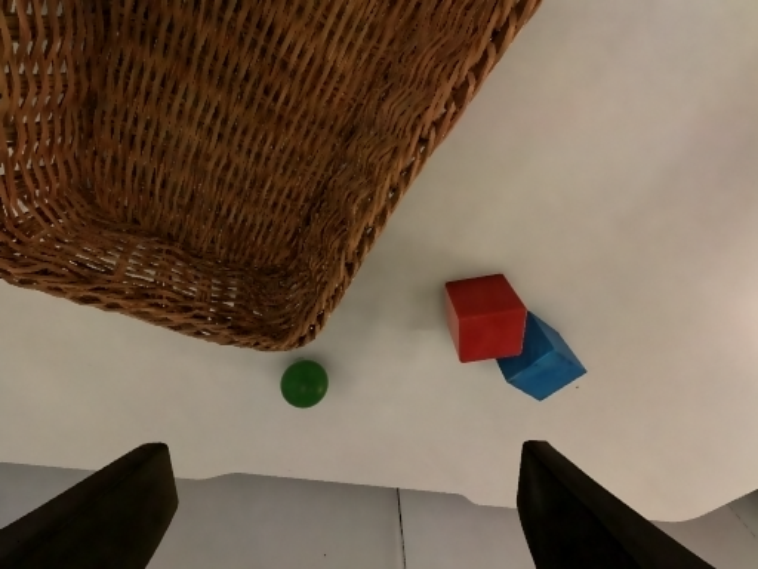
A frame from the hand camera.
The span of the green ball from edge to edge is forty-two millimetres.
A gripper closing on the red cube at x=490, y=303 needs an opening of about sixty-six millimetres.
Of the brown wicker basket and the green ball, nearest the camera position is the brown wicker basket.
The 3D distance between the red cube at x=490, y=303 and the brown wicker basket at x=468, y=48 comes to one hundred sixty-three millimetres.
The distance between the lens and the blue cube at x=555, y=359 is two hundred sixty-six millimetres.
